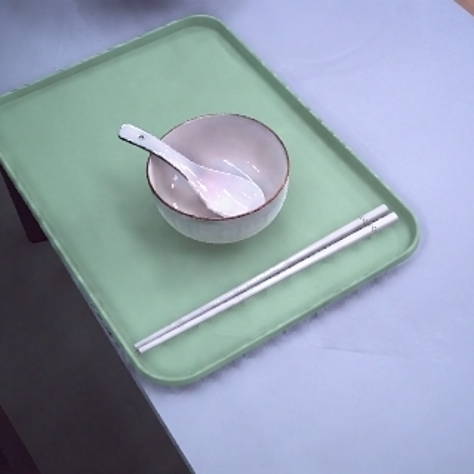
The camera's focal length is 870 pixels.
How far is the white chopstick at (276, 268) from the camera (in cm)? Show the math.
Actual size ≈ 24.3 cm
Opposite edges: (134, 347), (387, 207)
Size in the image = sqrt((387 - 134)^2 + (347 - 207)^2) = 289 px
Distance from the camera = focal length * actual size / size in the image = 870 * 24.3 / 289 = 73.2 cm
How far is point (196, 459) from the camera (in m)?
0.625
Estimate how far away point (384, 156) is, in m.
0.806
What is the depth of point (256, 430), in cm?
63.9
